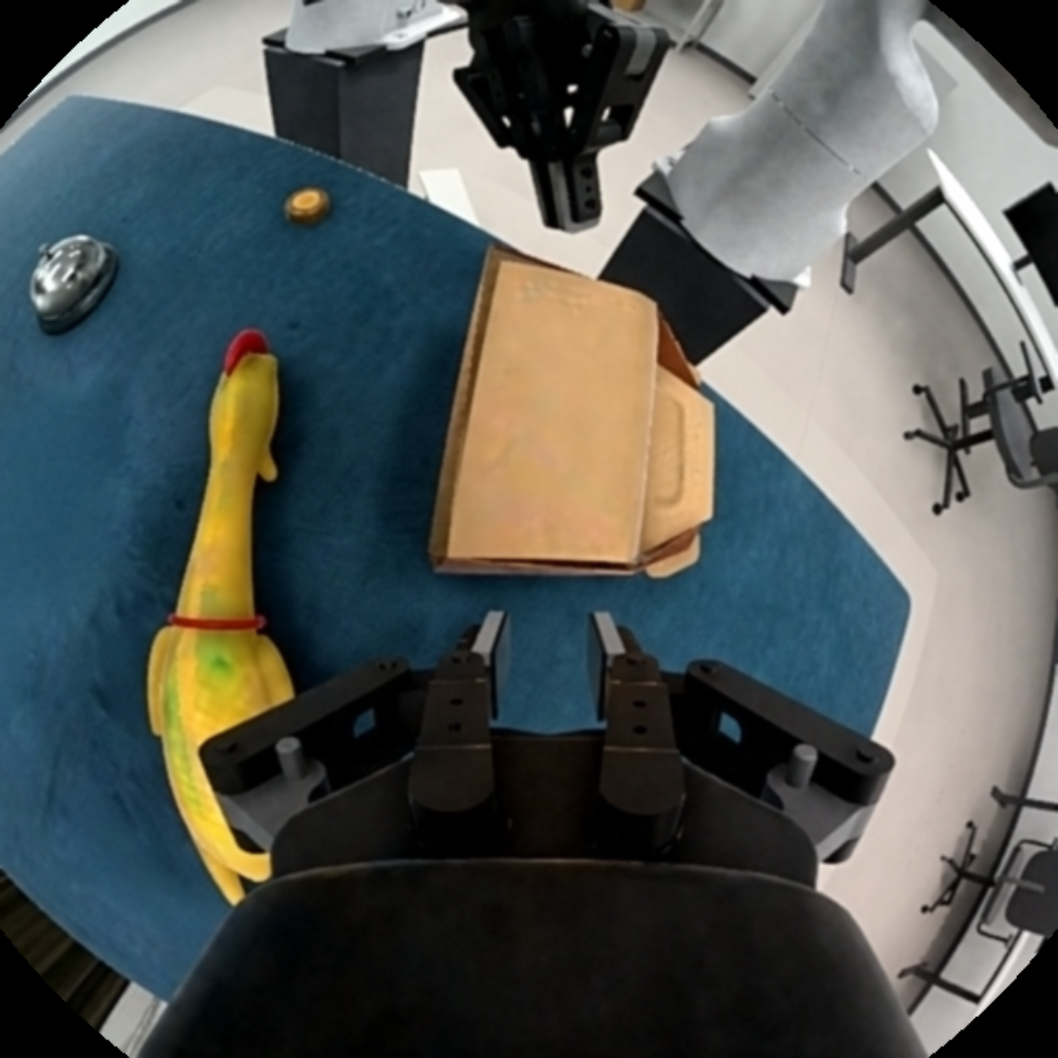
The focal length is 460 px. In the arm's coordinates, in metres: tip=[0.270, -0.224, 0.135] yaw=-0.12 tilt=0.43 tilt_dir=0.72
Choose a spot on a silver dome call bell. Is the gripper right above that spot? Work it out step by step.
Silver dome call bell: pixel (81, 276)
Where the gripper would land: (500, 629)
Offset right in the image ~ -0.301 m
Offset up in the image ~ 0.201 m
Image right, in the arm's axes = (cos(yaw), sin(yaw)) = (cos(-0.12), sin(-0.12)) = (0.993, -0.120)
Image up, in the arm's axes = (-sin(yaw), cos(yaw)) = (0.120, 0.993)
Move = offset right * image right + offset up * image up = -0.301 * (0.993, -0.120) + 0.201 * (0.120, 0.993) = (-0.275, 0.236) m
New position = tip + move = (0.270, -0.224) + (-0.275, 0.236) = (-0.005, 0.012) m
Length of the move = sqrt((-0.275)**2 + 0.236**2) = 0.362 m
Lined up (within 0.02 m)? 0.362 >= 0.02, so no
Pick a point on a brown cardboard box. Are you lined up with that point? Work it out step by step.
Brown cardboard box: pixel (561, 435)
Where the gripper would land: (500, 629)
Offset right in the image ~ 0.003 m
Offset up in the image ~ 0.074 m
Image right, in the arm's axes = (cos(yaw), sin(yaw)) = (cos(-0.12), sin(-0.12)) = (0.993, -0.120)
Image up, in the arm's axes = (-sin(yaw), cos(yaw)) = (0.120, 0.993)
Move = offset right * image right + offset up * image up = 0.003 * (0.993, -0.120) + 0.074 * (0.120, 0.993) = (0.012, 0.073) m
New position = tip + move = (0.270, -0.224) + (0.012, 0.073) = (0.282, -0.151) m
Length of the move = sqrt(0.012**2 + 0.073**2) = 0.074 m
Lined up (within 0.02 m)? 0.074 >= 0.02, so no
